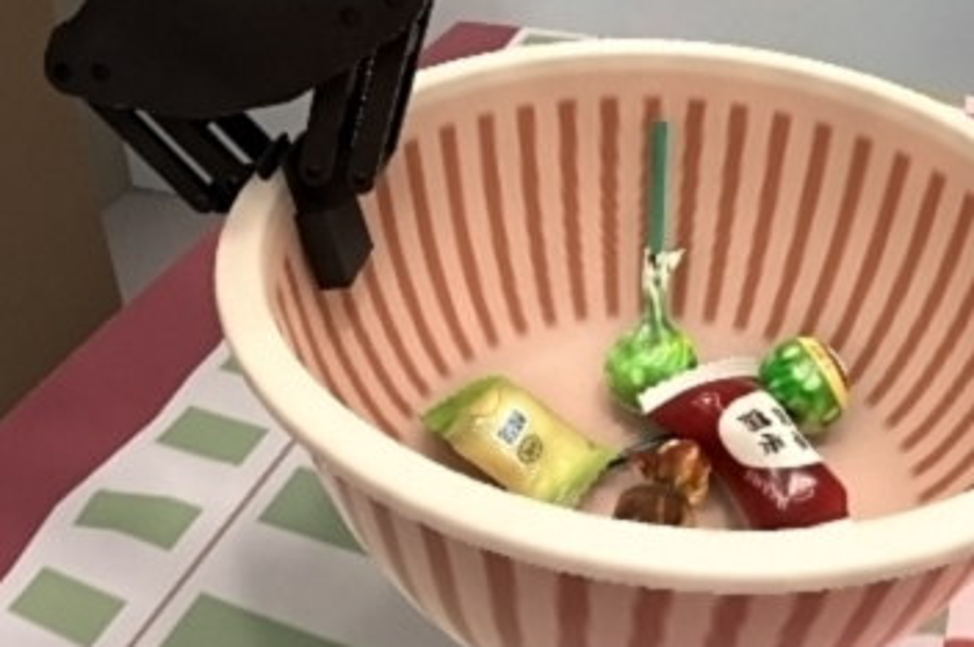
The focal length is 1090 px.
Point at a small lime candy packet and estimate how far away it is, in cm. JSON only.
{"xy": [563, 454], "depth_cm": 26.4}
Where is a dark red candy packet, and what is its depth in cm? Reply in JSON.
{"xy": [715, 416], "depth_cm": 25.7}
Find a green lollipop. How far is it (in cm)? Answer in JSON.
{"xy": [629, 371], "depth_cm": 27.5}
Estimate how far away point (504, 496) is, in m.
0.155
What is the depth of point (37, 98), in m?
1.318
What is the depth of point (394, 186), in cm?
27.5
